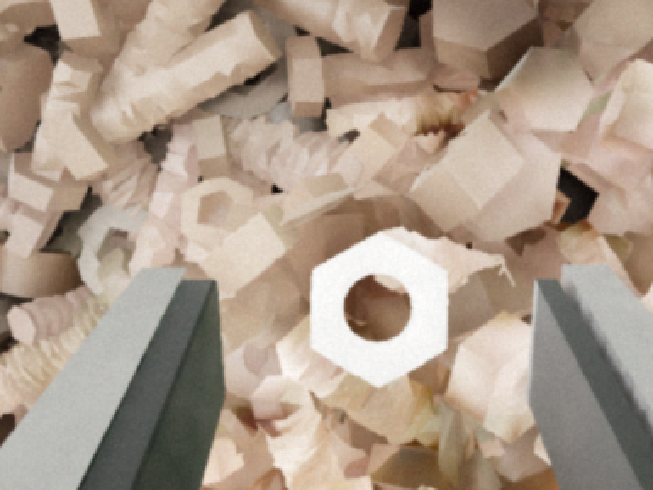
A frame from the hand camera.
**How far back from the spot at 223,395 is the spot at 514,190 along the optical axis (meters)?**
The spot at 514,190 sits 0.02 meters further back.

**Out of the spot at 36,258 and the spot at 538,189, which is closer in?**
The spot at 538,189 sits closer.

**Looking at this photo, what's the depth of the white hex nut at 407,345 (meters)?**
Roughly 0.08 meters from the viewpoint.

